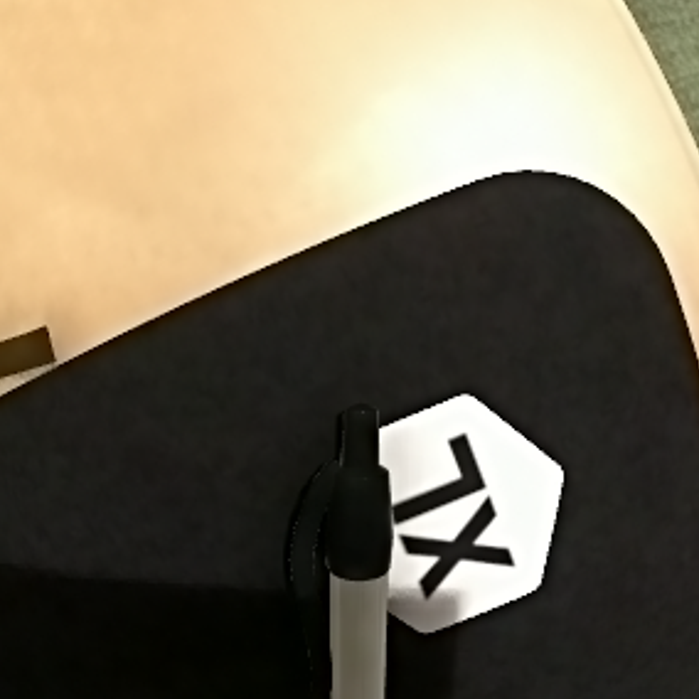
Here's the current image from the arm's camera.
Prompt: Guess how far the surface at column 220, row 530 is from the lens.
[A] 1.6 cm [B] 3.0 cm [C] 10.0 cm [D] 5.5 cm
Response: [C] 10.0 cm

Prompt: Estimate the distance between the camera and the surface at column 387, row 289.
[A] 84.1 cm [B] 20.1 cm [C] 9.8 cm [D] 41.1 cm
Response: [C] 9.8 cm

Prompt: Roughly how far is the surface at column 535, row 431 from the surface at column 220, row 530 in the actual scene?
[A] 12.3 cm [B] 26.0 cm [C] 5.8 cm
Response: [C] 5.8 cm

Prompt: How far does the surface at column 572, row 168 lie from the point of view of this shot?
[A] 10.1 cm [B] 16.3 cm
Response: [A] 10.1 cm

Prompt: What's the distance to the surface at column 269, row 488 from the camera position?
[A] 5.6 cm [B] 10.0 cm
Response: [B] 10.0 cm

